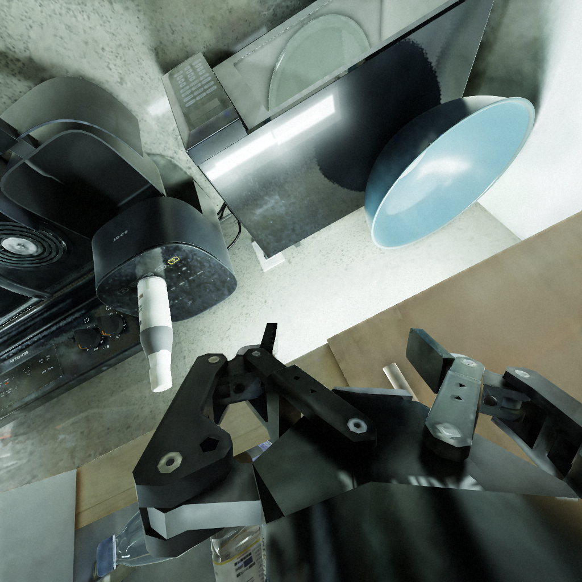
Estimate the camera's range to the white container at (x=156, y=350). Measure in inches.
16 inches
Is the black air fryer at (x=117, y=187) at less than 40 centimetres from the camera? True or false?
false
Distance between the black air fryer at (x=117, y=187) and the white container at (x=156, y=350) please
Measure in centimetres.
44 centimetres
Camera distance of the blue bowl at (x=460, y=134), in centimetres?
46 centimetres
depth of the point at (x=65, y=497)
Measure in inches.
12 inches
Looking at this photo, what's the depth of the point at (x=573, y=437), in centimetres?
8 centimetres
